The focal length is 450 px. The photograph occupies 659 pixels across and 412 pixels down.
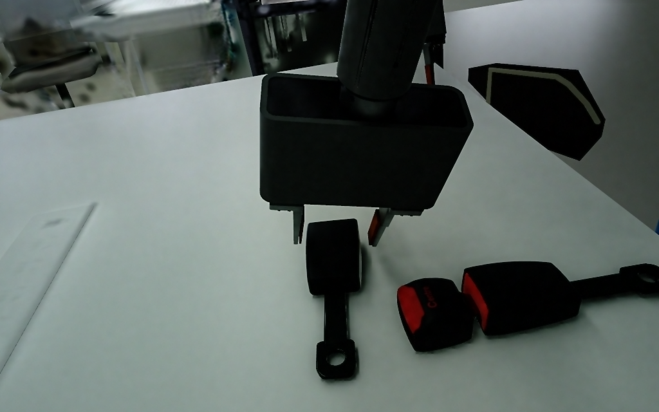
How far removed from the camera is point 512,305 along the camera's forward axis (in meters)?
0.323

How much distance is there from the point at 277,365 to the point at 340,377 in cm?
5.2

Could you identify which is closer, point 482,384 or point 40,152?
point 482,384

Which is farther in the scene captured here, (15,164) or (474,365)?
(15,164)

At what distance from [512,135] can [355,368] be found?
421 millimetres

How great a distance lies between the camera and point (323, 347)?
34.0 cm

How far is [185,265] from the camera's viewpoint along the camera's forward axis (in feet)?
1.507

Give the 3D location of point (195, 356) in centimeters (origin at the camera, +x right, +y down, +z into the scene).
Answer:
(-10.6, 11.9, 35.9)

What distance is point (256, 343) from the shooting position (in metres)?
0.363

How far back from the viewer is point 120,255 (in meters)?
0.488

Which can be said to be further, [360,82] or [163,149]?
[163,149]

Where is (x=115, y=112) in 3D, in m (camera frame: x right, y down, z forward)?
(-0.427, -0.187, 0.904)

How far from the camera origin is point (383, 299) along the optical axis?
15.19 inches

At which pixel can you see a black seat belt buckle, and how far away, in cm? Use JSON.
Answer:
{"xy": [341, 252], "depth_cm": 40.0}

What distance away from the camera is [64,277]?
46.8 centimetres

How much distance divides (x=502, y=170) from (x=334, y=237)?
245mm

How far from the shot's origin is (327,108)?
0.286 m

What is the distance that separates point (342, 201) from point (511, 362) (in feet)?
0.543
